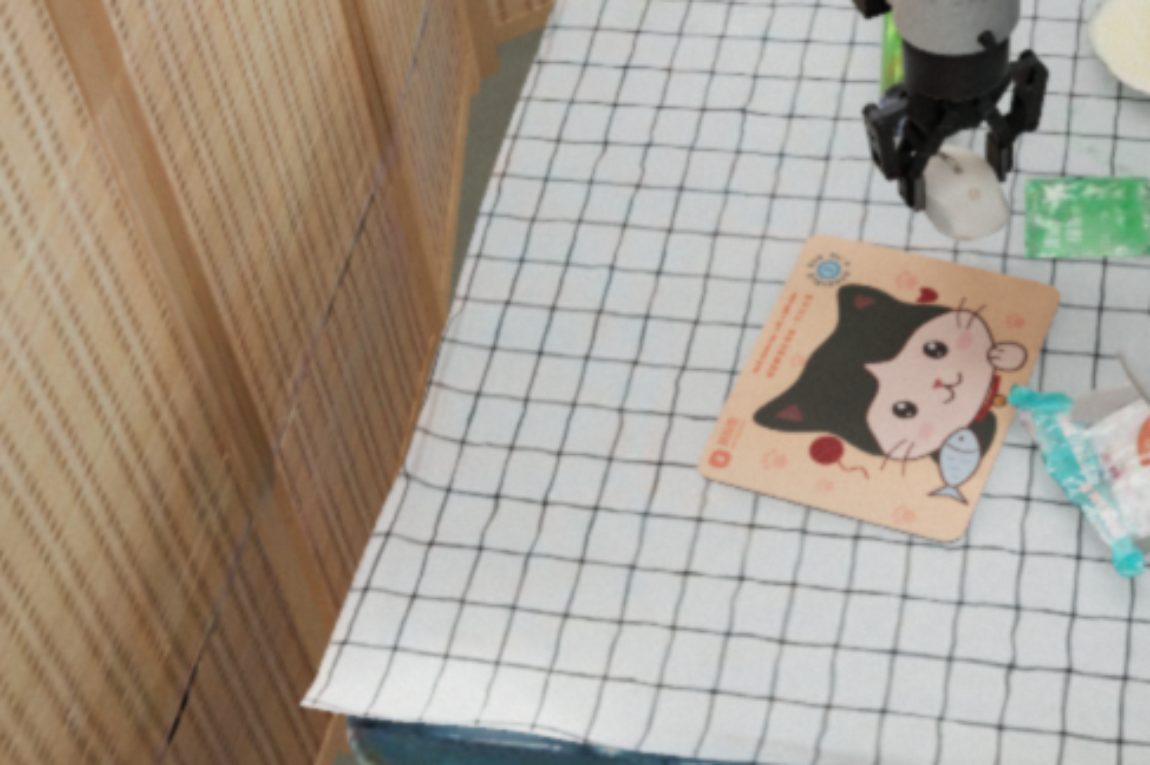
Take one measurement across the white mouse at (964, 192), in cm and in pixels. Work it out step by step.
Physical size ≈ 5.7 cm
Edge pixels: (925, 192), (1003, 192)
Size in the image = 1003 - 925 = 78 px
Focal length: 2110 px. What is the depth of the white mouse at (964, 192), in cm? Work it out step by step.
Depth = focal length * physical size / size in the image = 2110 * 5.7 / 78 = 154.2 cm
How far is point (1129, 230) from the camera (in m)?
1.661
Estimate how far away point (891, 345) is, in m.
1.614
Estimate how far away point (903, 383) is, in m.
1.588
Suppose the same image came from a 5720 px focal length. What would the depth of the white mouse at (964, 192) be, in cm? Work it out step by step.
Depth = focal length * physical size / size in the image = 5720 * 5.7 / 78 = 418.0 cm
